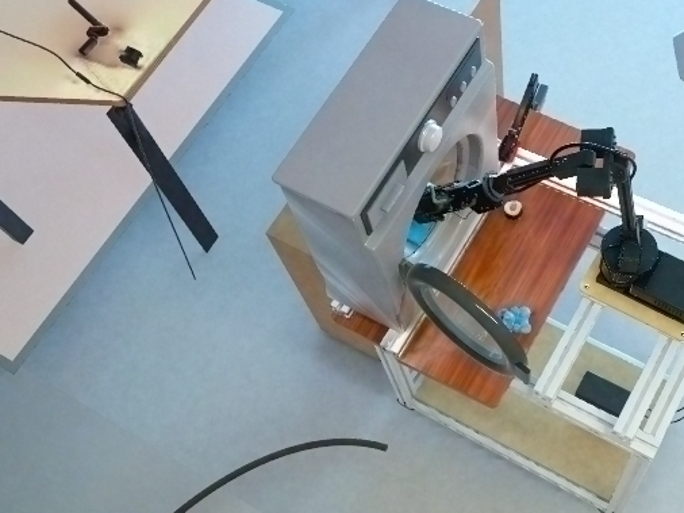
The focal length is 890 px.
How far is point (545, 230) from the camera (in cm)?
175.4
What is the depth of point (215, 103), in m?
2.85
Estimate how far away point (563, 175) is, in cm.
134.6
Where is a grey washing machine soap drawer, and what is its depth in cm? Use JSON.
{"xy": [391, 194], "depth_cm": 131.2}
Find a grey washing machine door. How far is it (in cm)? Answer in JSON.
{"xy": [472, 333], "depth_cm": 149.6}
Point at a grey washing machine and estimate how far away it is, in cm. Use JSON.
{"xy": [335, 173], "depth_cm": 127.3}
